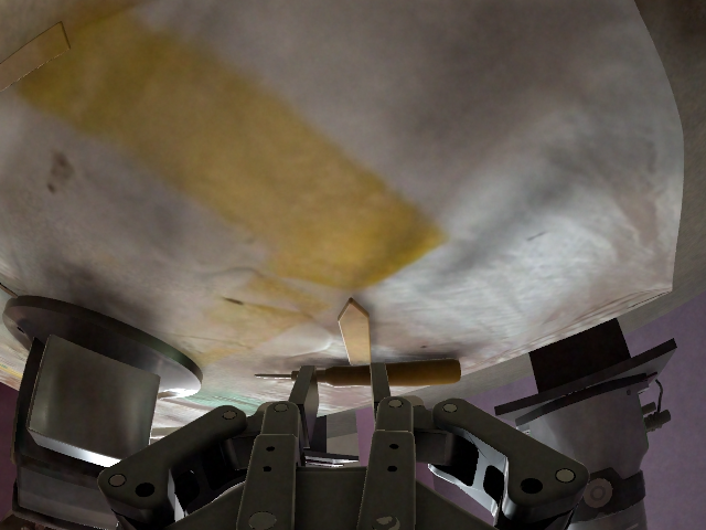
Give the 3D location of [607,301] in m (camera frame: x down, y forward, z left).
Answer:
(0.021, 0.164, -0.147)

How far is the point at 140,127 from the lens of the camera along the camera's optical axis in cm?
7.8

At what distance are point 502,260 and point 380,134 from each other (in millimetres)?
77

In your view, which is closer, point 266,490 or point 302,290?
point 266,490

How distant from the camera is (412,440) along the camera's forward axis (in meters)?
0.086

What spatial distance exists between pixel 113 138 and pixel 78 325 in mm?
134

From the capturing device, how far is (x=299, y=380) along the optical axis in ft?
0.469

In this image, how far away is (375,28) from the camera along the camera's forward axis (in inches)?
2.44

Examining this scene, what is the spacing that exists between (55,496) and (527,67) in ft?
1.088

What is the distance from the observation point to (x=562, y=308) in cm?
17.0

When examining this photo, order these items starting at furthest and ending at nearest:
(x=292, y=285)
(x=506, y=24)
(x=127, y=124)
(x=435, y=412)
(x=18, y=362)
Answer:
1. (x=18, y=362)
2. (x=292, y=285)
3. (x=435, y=412)
4. (x=127, y=124)
5. (x=506, y=24)

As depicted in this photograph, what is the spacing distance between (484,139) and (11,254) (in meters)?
0.211

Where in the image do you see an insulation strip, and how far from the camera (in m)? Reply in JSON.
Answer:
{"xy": [40, 44], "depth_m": 0.050}

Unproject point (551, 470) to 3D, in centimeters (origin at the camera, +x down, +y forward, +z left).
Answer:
(5.3, 6.9, -5.1)

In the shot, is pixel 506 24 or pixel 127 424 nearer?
pixel 506 24

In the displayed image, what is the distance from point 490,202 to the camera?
10.7 cm

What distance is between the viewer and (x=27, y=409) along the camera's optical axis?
0.132 meters

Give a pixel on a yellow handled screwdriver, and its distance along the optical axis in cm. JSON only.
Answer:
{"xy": [452, 370], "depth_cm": 20.3}

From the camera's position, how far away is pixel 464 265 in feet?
0.442
